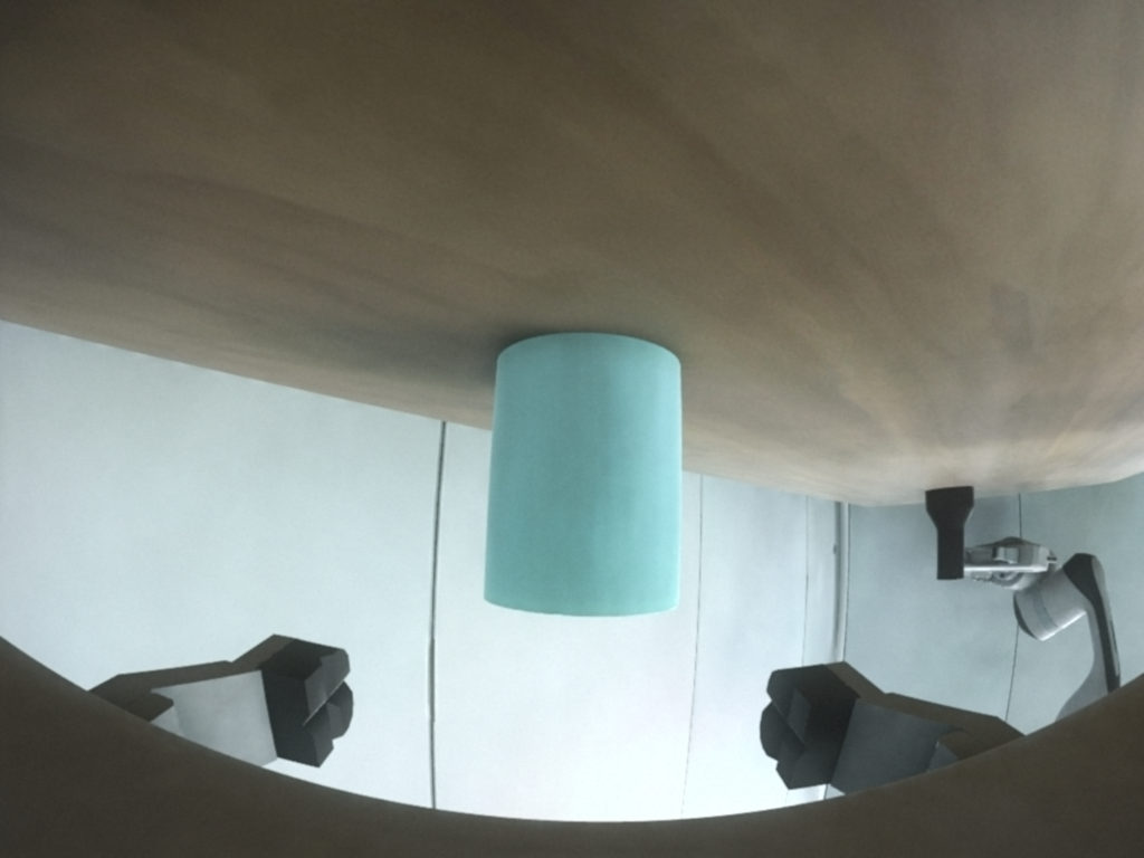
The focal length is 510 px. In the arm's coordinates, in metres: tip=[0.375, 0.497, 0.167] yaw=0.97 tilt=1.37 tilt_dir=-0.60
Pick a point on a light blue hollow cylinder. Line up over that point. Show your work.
Light blue hollow cylinder: at (553, 453)
Spot straight below the gripper: (575, 247)
Gap right in the image ≈ -0.004 m
Gap up in the image ≈ -0.047 m
Image right, in the arm's axes = (cos(yaw), sin(yaw)) = (cos(0.97), sin(0.97)) = (0.565, 0.825)
Image up, in the arm's axes = (-sin(yaw), cos(yaw)) = (-0.825, 0.565)
Move = gap right × image right + gap up × image up = -0.004 × (0.565, 0.825) + (-0.047) × (-0.825, 0.565) = (0.037, -0.030) m
Target = tip + move = (0.375, 0.497) + (0.037, -0.030) = (0.412, 0.467) m
Length of the move = √(0.037² + (-0.030)²) = 0.048 m
Lined up before the move (within 0.02 m)? 0.048 ≥ 0.02, so no
